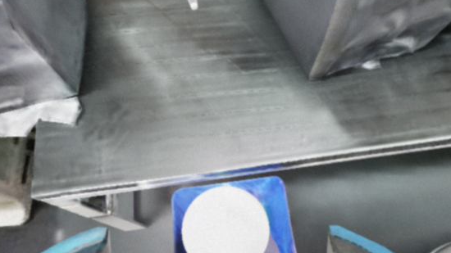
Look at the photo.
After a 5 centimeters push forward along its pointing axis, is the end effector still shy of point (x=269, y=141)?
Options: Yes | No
Yes
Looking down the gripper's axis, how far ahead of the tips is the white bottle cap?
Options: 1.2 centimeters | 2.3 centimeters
1.2 centimeters
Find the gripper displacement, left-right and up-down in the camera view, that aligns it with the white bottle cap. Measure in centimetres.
right: 0.8 centimeters / up: 0.4 centimeters
